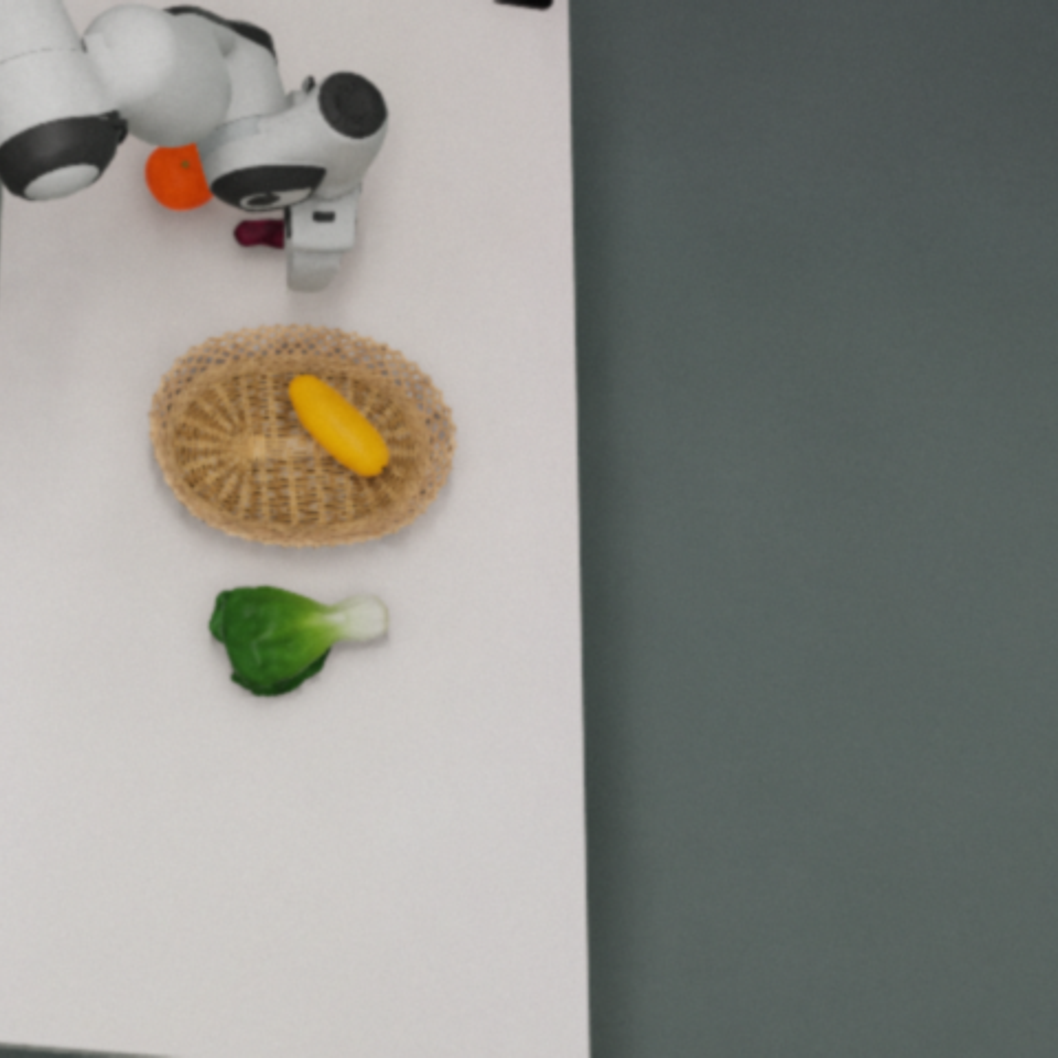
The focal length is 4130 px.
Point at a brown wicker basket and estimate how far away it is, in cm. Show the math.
Location: (217, 430)
Opposite edges: (150, 436), (454, 436)
Size in the image = 454 - 150 = 304 px
True size ≈ 30.7 cm
Depth = focal length * true size / size in the image = 4130 * 30.7 / 304 = 417.1 cm
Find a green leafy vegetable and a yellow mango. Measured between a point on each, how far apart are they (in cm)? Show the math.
Green leafy vegetable: at (296, 631), depth ≈ 404.4 cm
Yellow mango: at (331, 408), depth ≈ 412.0 cm
Difference in the image plane ≈ 22.2 cm
Depth difference = 412.0 - 404.4 = 7.6 cm
Distance = sqrt(difference in the image plane^2 + depth difference^2) = sqrt(22.2^2 + 7.6^2) = 23.5 cm
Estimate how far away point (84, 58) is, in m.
3.58
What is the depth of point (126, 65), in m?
3.59
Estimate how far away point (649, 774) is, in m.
4.97
